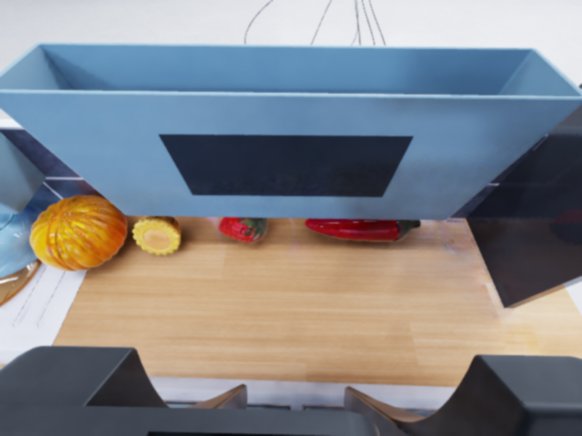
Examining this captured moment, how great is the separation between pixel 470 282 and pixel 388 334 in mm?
87

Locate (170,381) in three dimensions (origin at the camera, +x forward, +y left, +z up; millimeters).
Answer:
(173, 79, -108)

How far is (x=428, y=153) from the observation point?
0.133 meters

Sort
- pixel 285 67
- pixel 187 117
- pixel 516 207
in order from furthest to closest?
pixel 516 207 > pixel 285 67 > pixel 187 117

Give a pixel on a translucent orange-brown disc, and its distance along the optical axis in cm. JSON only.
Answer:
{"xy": [16, 282], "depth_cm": 21.2}

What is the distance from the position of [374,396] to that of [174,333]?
0.146 meters

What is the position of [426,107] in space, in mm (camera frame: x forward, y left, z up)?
(111, -57, 46)

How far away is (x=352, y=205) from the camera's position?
0.177 m

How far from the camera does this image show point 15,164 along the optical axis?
0.188m

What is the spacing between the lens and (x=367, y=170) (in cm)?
14.5

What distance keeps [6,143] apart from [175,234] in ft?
0.410

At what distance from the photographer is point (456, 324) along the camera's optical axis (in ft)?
0.663

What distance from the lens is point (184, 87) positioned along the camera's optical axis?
0.490ft

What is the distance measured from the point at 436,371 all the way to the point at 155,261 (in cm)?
23.5

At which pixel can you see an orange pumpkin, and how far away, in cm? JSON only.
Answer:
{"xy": [99, 230], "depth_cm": 20.5}

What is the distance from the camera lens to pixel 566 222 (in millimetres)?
163

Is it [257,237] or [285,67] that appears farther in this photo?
[257,237]

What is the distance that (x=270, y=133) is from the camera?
0.124 m

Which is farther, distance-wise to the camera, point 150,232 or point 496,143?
point 150,232
